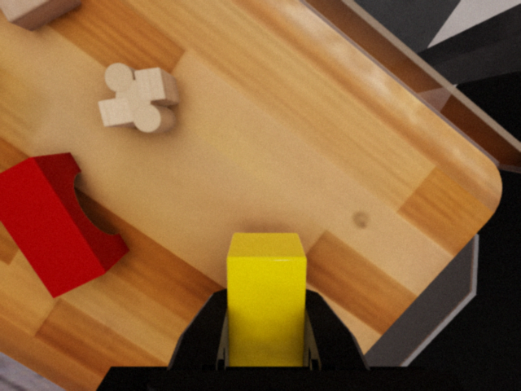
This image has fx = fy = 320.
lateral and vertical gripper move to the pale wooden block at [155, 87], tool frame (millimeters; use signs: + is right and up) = -46, 96
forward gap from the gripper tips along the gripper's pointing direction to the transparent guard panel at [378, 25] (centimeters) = 1.0
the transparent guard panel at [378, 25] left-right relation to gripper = right
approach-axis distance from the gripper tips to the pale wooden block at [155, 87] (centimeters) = 1.1
